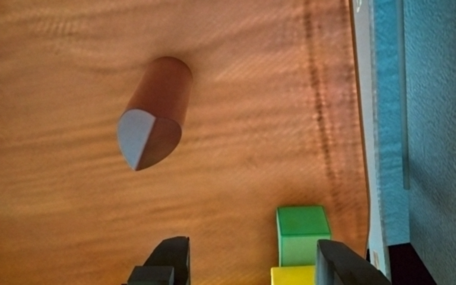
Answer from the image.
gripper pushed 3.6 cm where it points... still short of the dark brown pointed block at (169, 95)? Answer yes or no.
No.
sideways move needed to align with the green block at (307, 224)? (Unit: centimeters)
Right: 3.7 cm.
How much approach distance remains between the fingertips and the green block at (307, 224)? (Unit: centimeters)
7.8 cm.
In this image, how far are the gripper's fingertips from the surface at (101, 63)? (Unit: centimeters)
13.5 cm.
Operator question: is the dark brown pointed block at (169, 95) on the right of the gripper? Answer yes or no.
No.
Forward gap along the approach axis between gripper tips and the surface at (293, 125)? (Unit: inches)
3.1 in.
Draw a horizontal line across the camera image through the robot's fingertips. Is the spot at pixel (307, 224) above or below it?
Above.
